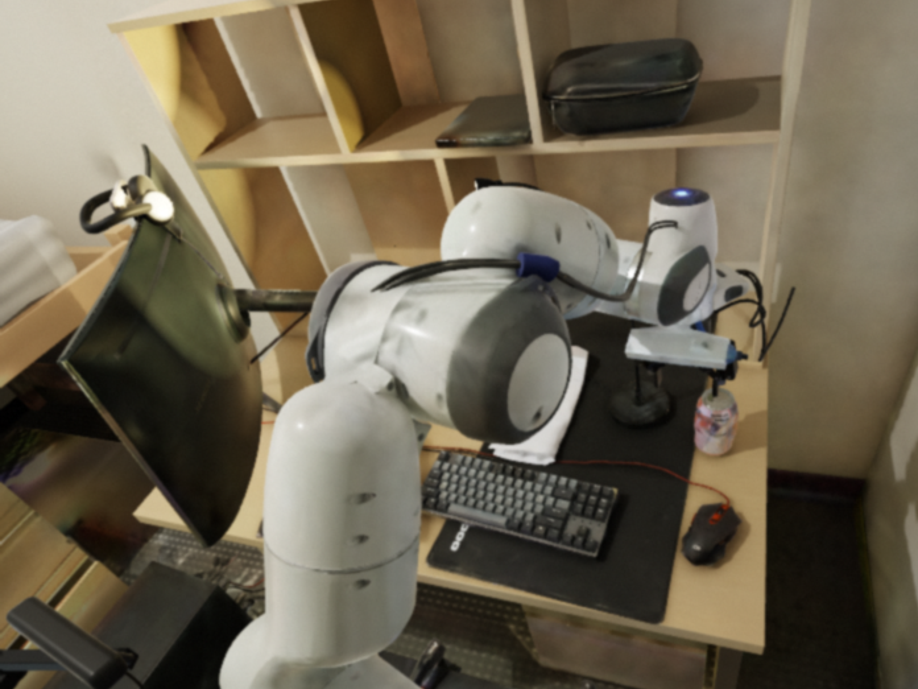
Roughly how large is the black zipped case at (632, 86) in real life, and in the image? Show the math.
True size: about 24.7 cm
Opposite edges: (542, 96), (698, 79)
Size in pixels = sqrt((698 - 542)^2 + (96 - 79)^2) = 157 px
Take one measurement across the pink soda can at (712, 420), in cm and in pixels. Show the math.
True size: about 7.0 cm
Opposite edges: (695, 419), (737, 423)
Size in pixels = sqrt((737 - 695)^2 + (423 - 419)^2) = 42 px
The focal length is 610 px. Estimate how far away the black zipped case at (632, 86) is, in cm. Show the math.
Distance = focal length * true size / size in pixels = 610 * 24.7 / 157 = 96.0 cm
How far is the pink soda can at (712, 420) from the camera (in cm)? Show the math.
Distance = focal length * true size / size in pixels = 610 * 7.0 / 42 = 101.7 cm
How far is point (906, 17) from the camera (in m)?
1.011
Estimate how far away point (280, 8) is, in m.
1.321
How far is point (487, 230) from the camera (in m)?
0.451
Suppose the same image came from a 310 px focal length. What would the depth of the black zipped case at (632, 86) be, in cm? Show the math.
Distance = focal length * true size / size in pixels = 310 * 24.7 / 157 = 48.8 cm
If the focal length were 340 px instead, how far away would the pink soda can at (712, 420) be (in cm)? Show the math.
Distance = focal length * true size / size in pixels = 340 * 7.0 / 42 = 56.7 cm
